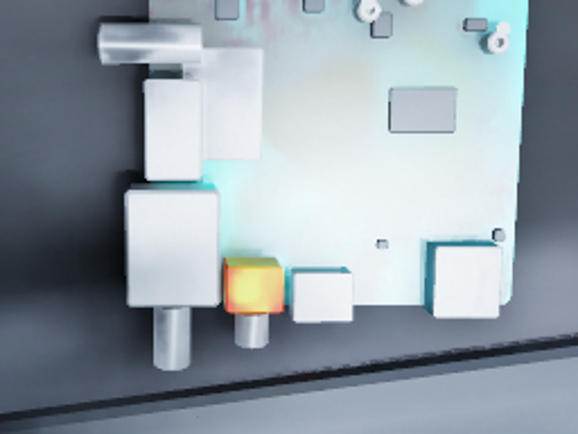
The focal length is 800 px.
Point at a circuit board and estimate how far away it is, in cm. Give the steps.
Position in the image: (364, 73)
Endpoints: (144, 139), (521, 97)
Span in the image = √((521 - 144)² + (139 - 97)²) = 379 px
Real span ≈ 9.0 cm
Depth = focal length × real span / span in the image = 800 × 9.0 / 379 = 19.0 cm
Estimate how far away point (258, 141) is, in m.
0.189
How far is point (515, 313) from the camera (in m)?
0.201
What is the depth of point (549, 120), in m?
0.194
